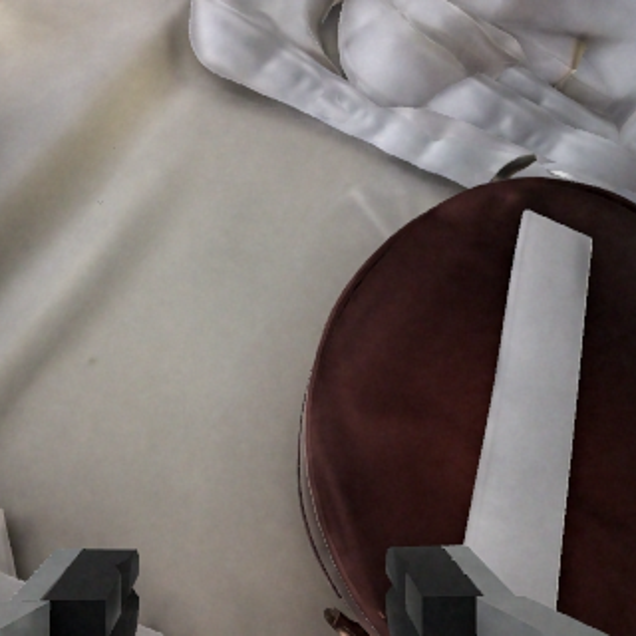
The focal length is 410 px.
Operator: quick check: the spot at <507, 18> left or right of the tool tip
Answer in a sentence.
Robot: From the hand's current position, the spot at <507, 18> is to the right.
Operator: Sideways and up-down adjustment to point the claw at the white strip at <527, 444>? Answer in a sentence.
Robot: Getting the TCP in line with the white strip at <527, 444> takes 3.7 inches to the right and 0.3 inches up.
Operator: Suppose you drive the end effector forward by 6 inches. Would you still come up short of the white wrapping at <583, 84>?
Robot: yes
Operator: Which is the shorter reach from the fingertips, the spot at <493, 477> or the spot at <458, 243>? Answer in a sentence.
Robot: Comparing the spot at <493, 477> with the spot at <458, 243>, the fingertips are nearer to the spot at <493, 477>.
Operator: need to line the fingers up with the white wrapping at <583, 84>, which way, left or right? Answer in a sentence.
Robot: To center on the white wrapping at <583, 84>, the arm must translate right.
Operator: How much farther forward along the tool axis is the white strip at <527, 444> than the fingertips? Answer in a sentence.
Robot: Along the tool axis, the white strip at <527, 444> sits beyond the tool tip by 2.5 inches.
